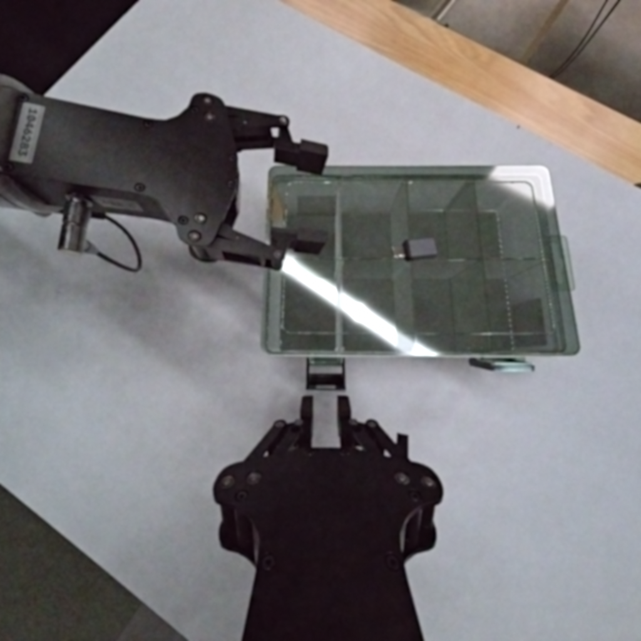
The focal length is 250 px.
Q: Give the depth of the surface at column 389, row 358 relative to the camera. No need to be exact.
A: roughly 0.20 m
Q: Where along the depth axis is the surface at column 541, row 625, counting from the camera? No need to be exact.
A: roughly 0.17 m
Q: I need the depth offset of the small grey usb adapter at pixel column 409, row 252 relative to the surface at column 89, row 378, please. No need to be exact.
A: roughly -0.05 m
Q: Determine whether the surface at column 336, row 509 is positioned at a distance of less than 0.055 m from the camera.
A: no
